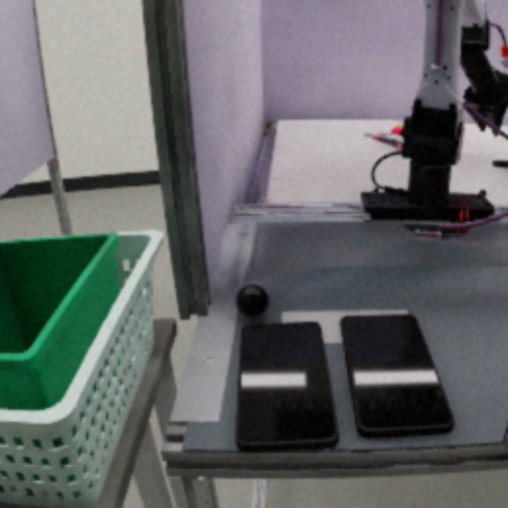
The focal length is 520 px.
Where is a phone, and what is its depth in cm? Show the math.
Location: (287, 399)
Endpoints: (237, 389), (331, 384)
Apparent size = √((331 - 237)² + (389 - 384)²) = 94 px
Real size ≈ 7.5 cm
Distance from the camera = focal length × real size / apparent size = 520 × 7.5 / 94 = 41.5 cm
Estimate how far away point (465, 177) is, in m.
0.935
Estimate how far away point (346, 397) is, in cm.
41.8
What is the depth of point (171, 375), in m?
0.547
